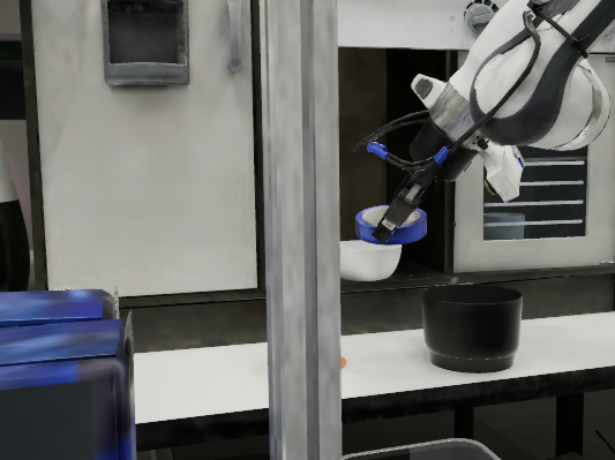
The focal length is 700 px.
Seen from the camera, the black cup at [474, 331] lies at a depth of 833 mm.
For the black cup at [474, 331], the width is 118 mm.
